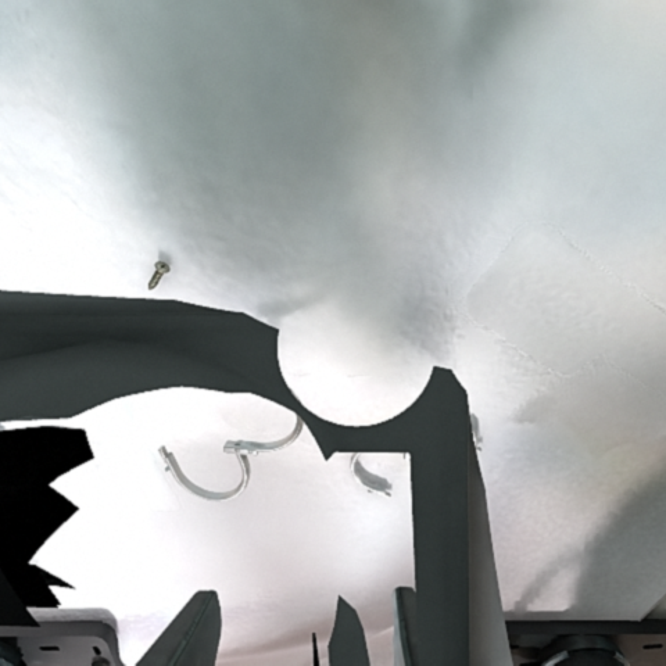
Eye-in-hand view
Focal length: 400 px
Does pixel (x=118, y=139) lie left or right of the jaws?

Left

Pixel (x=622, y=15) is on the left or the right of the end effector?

Right

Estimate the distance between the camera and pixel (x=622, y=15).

137 mm

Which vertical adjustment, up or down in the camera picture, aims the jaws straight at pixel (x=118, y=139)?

Up

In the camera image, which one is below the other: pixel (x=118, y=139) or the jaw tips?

The jaw tips

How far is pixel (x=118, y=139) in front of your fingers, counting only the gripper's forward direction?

120 mm

